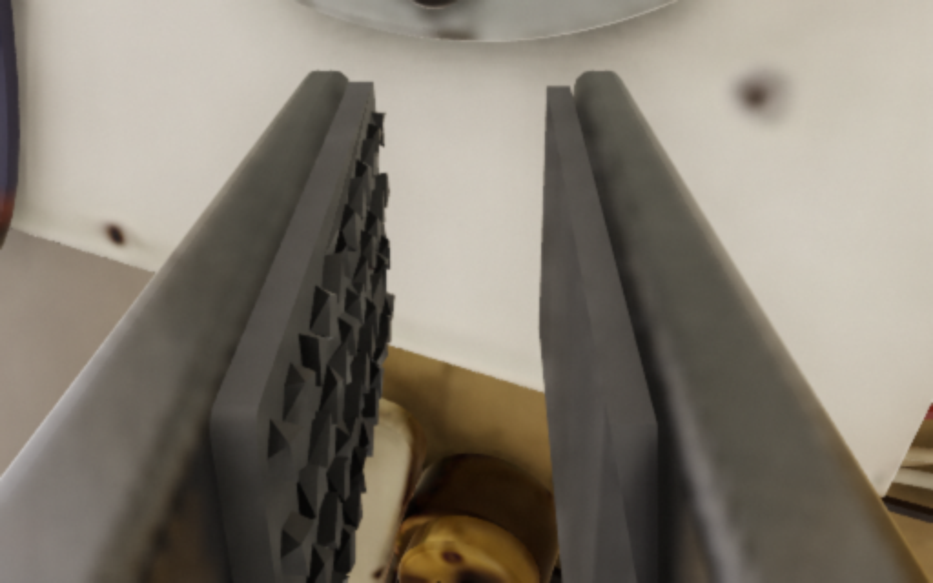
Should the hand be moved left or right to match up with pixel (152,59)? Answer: Left.
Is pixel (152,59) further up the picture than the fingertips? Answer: Yep.
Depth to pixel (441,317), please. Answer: 14.3 cm.
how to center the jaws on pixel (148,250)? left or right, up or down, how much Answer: Left: 5.1 cm and down: 3.2 cm.
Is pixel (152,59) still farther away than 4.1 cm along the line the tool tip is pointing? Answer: Yep.
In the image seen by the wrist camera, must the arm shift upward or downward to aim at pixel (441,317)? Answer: Down.
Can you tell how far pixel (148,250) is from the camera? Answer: 15.5 cm.
